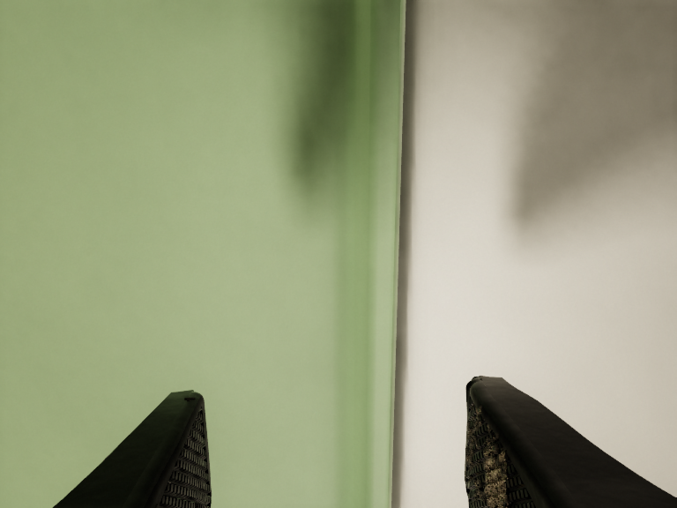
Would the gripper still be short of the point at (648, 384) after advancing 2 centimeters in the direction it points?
Yes
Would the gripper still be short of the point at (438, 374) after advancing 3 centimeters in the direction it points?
Yes
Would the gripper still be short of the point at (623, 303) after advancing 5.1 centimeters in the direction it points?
No
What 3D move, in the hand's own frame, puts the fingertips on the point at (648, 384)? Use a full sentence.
In the end effector's own frame, reaching the point at (648, 384) takes a move of 7.2 centimeters right, 1.5 centimeters down and 3.3 centimeters forward.
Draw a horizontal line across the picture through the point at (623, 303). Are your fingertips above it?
No.
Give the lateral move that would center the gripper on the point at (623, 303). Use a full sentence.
The side offset from the fingertips to the point at (623, 303) works out to 6.4 centimeters right.
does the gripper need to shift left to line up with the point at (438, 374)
No
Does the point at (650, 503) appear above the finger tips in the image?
No.
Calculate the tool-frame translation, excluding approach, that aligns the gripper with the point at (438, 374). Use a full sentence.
In the gripper's own frame, pointing the fingers straight at the point at (438, 374) calls for a shift of 2.6 centimeters right and 1.8 centimeters down.
